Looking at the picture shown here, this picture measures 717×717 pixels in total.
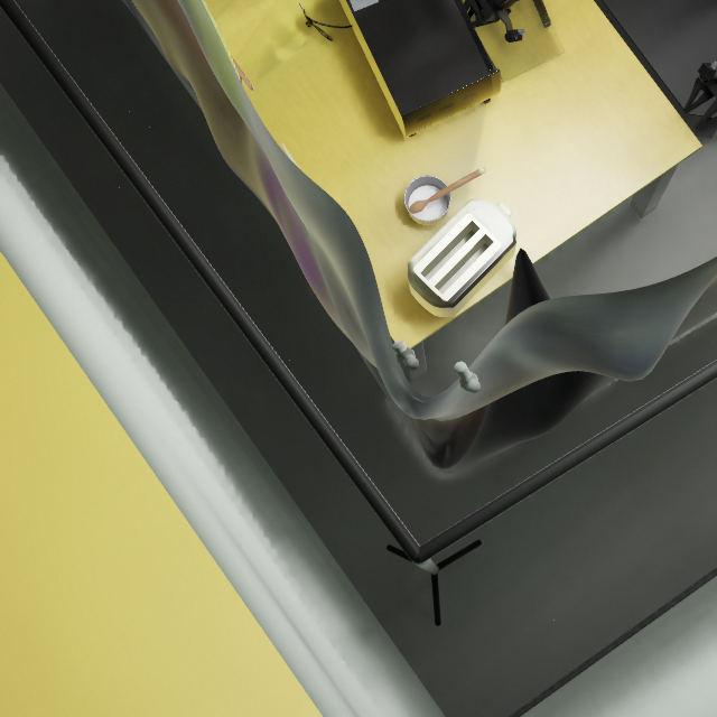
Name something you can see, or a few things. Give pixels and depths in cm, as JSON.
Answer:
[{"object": "white toaster", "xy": [444, 270], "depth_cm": 419.1}, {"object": "spoon", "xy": [419, 207], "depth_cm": 434.5}]

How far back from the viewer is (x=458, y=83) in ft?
13.77

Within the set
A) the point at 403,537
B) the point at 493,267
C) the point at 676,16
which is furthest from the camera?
the point at 676,16

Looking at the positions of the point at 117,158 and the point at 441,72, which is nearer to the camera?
the point at 117,158

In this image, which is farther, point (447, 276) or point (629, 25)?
point (629, 25)

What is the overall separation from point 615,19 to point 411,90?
0.93 meters

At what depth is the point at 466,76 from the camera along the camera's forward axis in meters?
4.20

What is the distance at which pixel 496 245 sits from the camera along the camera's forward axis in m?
4.19

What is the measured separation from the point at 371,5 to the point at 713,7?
109.3cm

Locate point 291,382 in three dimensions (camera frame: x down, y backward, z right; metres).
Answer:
(0.037, -3.056, -0.102)

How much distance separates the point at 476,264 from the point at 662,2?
3.659ft

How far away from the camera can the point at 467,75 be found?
13.771 feet

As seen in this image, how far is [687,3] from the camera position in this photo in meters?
4.91

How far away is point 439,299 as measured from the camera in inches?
164.72

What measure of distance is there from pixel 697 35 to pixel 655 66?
0.13 meters

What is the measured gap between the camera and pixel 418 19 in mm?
4217

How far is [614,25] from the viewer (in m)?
4.97

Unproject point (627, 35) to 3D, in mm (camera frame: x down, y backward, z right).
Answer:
(-796, -4914, 663)
